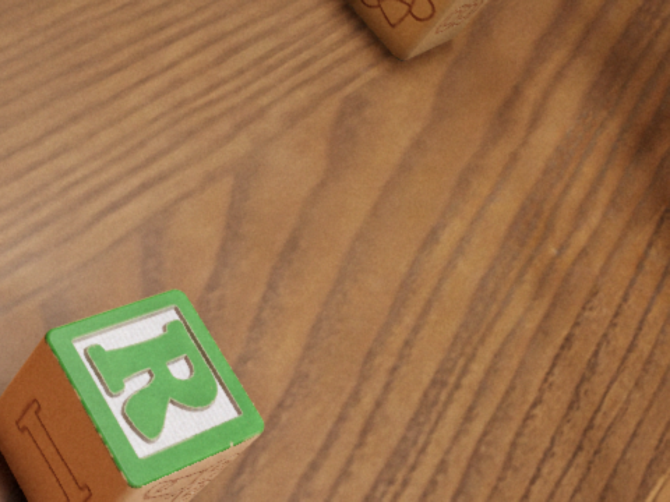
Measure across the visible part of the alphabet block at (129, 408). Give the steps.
Actual span ≈ 4.1 cm
Edges: (16, 478), (221, 352)
Span in pixels = √((221 − 16)² + (478 − 352)²) = 241 px
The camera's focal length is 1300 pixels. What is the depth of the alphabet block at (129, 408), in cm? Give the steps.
Depth = focal length × actual span / span in pixels = 1300 × 4.1 / 241 = 22.1 cm
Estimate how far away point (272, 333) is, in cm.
27.3
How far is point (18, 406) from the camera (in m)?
0.218
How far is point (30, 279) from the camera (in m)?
0.251
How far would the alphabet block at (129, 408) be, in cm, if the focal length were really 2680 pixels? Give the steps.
Depth = focal length × actual span / span in pixels = 2680 × 4.1 / 241 = 45.6 cm
